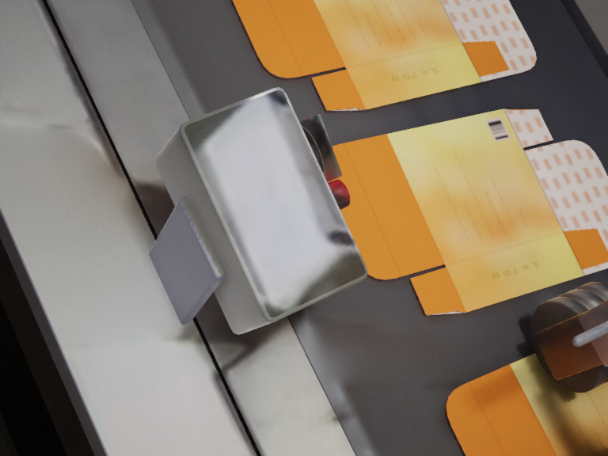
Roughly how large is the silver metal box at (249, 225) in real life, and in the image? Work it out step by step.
Actual size ≈ 10.2 cm
Endpoints: (207, 113), (284, 317)
Size in pixels = √((284 - 207)² + (317 - 113)²) = 218 px
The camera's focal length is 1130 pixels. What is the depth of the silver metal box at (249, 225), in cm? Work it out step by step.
Distance = focal length · actual size / size in pixels = 1130 · 10.2 / 218 = 52.9 cm
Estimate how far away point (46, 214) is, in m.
0.598
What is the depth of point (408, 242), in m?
0.666
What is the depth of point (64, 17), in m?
0.652
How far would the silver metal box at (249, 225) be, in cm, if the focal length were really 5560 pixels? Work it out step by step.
Distance = focal length · actual size / size in pixels = 5560 · 10.2 / 218 = 260.1 cm
